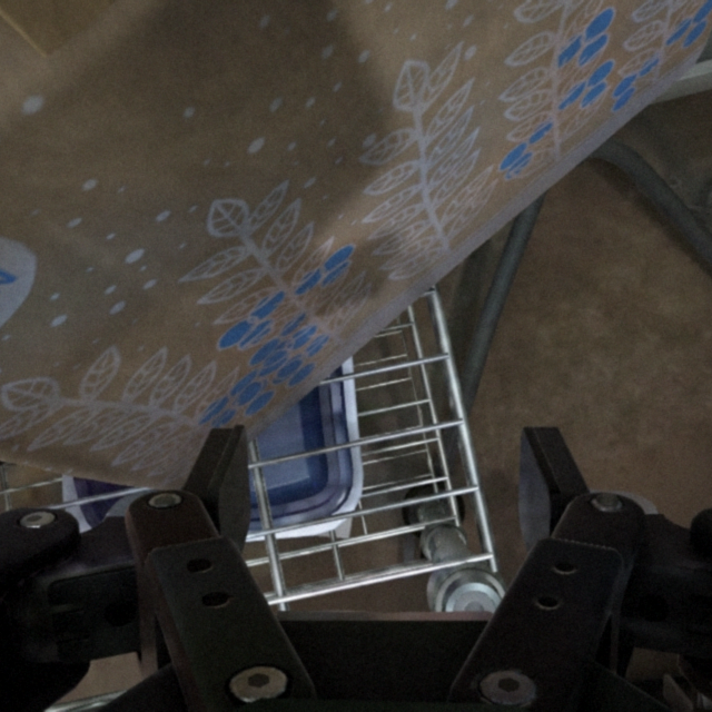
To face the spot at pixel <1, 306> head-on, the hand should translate 3.2 inches left and 1.2 inches up.
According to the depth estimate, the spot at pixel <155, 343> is 10.5 inches from the camera.
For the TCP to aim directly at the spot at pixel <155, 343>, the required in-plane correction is 2.6 inches left and 0.2 inches up.
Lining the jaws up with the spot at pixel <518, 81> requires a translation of 1.7 inches right and 3.1 inches up.
